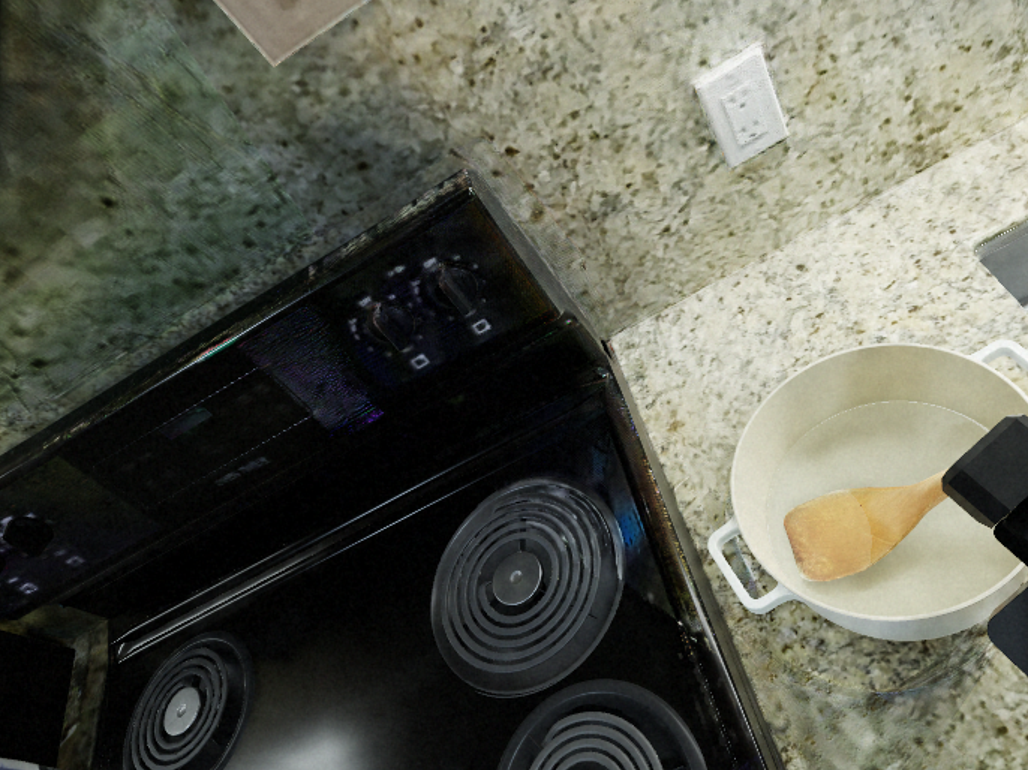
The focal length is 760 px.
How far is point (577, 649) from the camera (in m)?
0.742
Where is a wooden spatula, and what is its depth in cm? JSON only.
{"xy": [910, 507], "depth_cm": 64.8}
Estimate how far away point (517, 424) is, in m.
0.875
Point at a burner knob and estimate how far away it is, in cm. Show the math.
Position in the image: (384, 325)
Edge pixels: (370, 313), (412, 334)
Size in the image = √((412 - 370)² + (334 - 313)²) = 47 px
Actual size ≈ 4.3 cm
Depth = focal length · actual size / size in the image = 760 · 4.3 / 47 = 69.5 cm
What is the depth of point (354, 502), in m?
0.931
